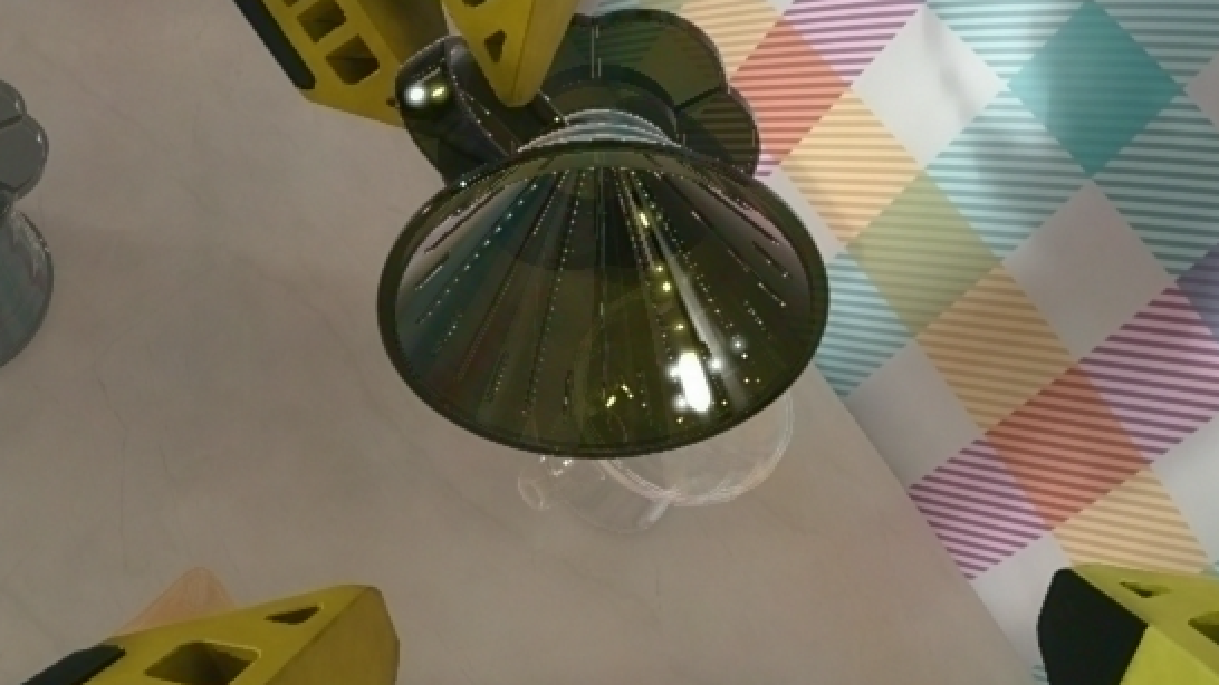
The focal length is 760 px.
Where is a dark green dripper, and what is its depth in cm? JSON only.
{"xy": [608, 315], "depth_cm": 22.2}
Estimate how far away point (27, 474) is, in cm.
20.9
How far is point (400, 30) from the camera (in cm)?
15.3
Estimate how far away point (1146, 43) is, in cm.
40.6
